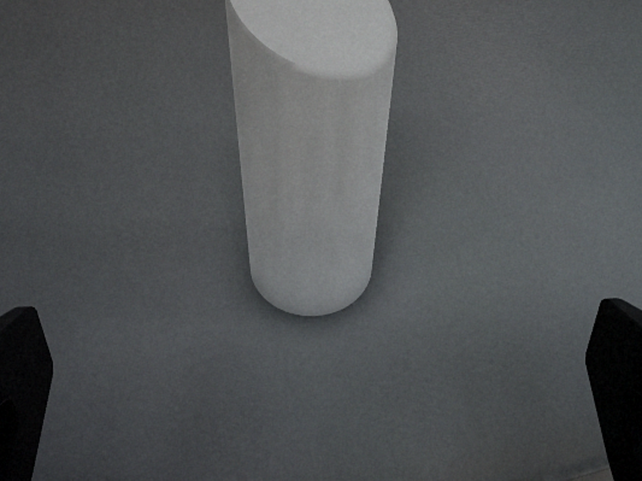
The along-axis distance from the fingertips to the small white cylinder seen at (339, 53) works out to 4.4 centimeters.
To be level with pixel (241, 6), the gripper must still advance 4.6 centimeters.
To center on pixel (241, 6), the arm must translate left.
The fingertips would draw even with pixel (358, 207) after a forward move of 5.2 centimeters.
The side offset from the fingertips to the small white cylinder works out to 0.4 centimeters to the right.
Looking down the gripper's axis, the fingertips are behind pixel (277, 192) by 4.8 centimeters.
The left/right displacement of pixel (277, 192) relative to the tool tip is 0.9 centimeters to the left.
